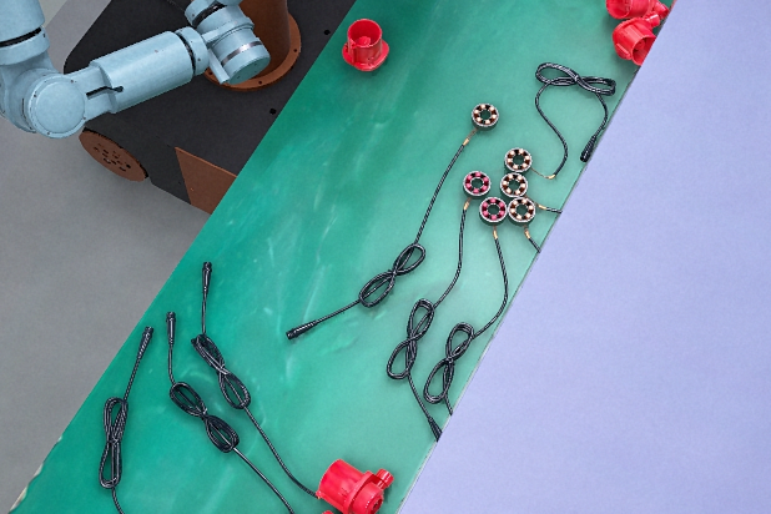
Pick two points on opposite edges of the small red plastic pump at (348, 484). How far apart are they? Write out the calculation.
True span ≈ 7.4 cm
Edges: (325, 472), (382, 501)
Apparent span = √((382 - 325)² + (501 - 472)²) = 64 px
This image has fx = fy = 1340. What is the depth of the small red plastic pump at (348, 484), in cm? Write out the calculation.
Distance = focal length × true span / apparent span = 1340 × 7.4 / 64 = 154.9 cm
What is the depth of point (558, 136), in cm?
178.8
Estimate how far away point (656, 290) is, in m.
1.129
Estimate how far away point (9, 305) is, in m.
2.446
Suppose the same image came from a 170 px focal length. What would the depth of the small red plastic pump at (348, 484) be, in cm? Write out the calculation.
Distance = focal length × true span / apparent span = 170 × 7.4 / 64 = 19.7 cm
